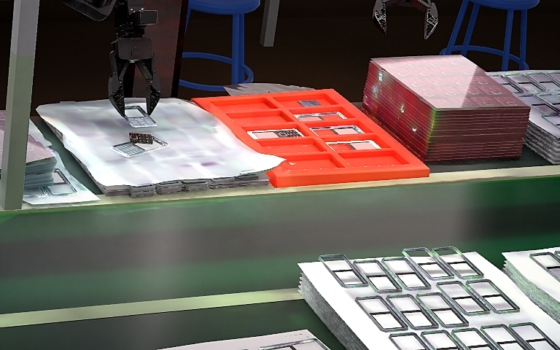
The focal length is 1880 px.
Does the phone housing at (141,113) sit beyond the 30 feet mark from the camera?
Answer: No
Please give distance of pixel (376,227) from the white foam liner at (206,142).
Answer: 1.5 feet
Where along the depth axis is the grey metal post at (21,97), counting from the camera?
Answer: 12.0 feet
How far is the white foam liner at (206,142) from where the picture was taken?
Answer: 13.6 feet
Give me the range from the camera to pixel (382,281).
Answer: 11.7 feet
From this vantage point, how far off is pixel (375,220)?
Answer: 13.0 feet
